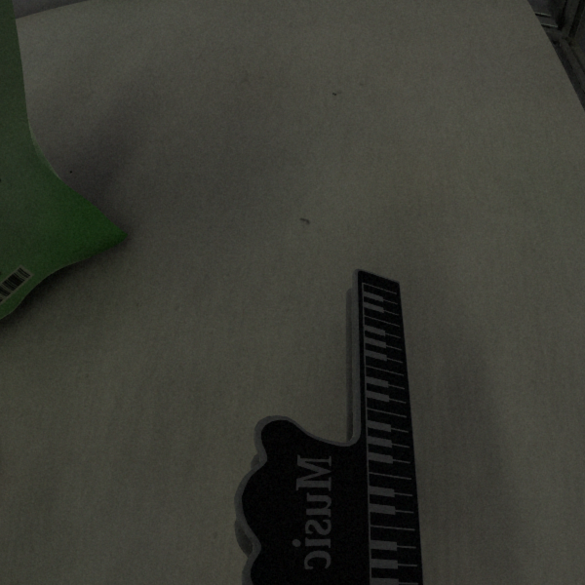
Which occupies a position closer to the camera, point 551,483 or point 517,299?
point 551,483

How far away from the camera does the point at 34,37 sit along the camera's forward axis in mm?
495

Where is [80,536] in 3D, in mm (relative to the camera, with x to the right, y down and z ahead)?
(-105, 113, 201)

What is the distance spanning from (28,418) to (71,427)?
0.030 meters

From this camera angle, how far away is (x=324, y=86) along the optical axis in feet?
1.177

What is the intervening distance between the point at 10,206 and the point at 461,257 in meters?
0.239

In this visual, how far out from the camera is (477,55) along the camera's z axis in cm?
37.6

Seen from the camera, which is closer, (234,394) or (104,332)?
(234,394)

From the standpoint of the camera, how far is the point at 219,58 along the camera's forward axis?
0.397 metres

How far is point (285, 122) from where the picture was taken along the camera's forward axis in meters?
0.337

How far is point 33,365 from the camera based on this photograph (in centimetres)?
25.3

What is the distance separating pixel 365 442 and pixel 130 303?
0.192 metres

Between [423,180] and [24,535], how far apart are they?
0.996 ft

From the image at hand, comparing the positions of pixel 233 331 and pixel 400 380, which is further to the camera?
pixel 233 331

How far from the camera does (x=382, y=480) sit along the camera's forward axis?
4.18 inches

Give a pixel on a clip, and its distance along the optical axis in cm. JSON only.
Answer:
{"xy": [305, 540], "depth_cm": 9.1}

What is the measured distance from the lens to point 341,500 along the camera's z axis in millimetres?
100

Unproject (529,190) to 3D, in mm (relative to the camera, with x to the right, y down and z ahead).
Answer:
(150, -68, 285)
